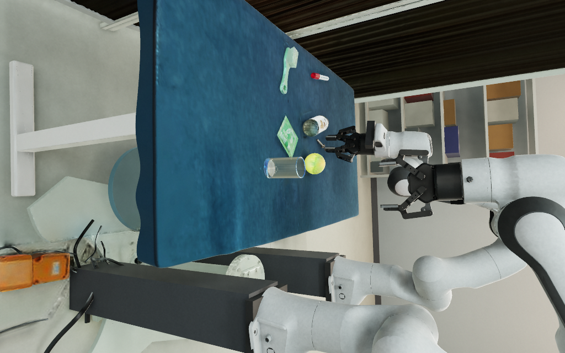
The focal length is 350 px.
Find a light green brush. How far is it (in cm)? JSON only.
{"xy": [287, 60], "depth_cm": 103.7}
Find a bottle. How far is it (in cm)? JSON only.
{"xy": [321, 123], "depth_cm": 113.8}
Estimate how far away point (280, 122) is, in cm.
100.3
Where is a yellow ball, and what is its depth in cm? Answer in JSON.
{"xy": [319, 164], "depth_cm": 109.4}
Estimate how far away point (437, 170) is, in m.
0.693
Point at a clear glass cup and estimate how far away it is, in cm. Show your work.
Pixel: (279, 166)
Edges: (263, 168), (305, 167)
Size in the image = √((305 - 263)² + (168 - 167)²) = 42 px
True size ≈ 11.1 cm
Distance from the camera = focal length · true size / size in the image = 350 · 11.1 / 42 = 92.5 cm
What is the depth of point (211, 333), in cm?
88.8
